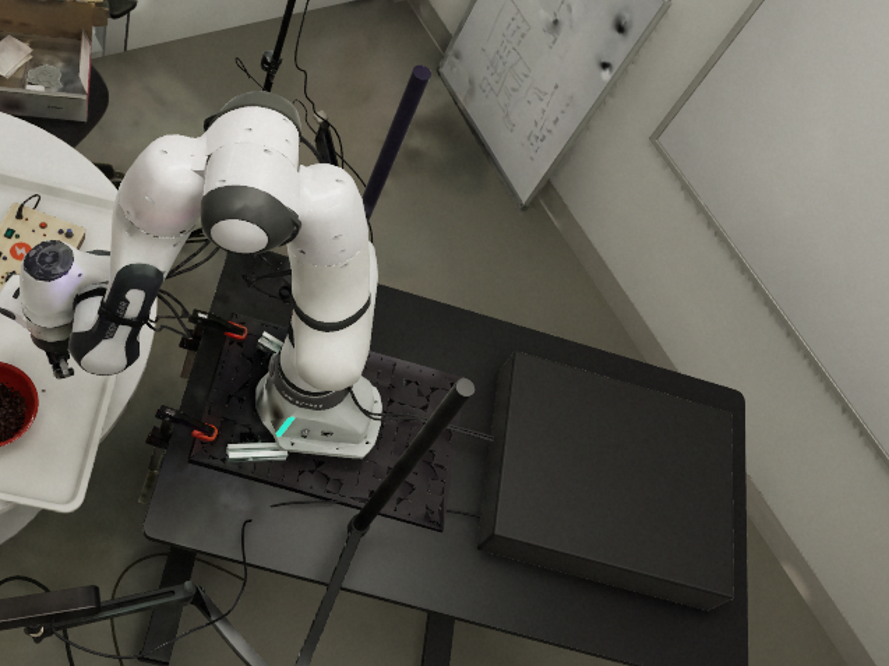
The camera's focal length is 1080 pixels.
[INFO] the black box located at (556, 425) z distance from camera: 6.4 ft
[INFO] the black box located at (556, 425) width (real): 1.5 ft
